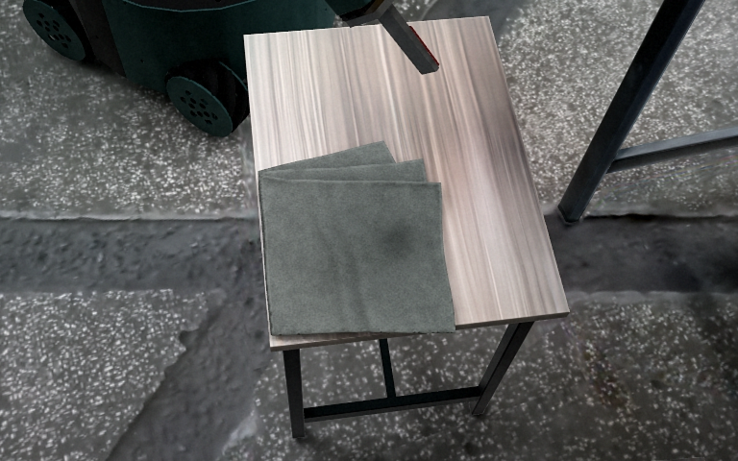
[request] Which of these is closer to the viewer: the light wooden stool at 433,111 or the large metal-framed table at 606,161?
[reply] the light wooden stool
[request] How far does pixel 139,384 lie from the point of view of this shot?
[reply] about 4.1 ft
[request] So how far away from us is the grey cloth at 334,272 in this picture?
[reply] about 2.8 ft
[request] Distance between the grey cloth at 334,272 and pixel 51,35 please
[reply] about 3.0 ft
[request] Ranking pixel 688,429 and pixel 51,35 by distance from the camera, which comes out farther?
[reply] pixel 51,35
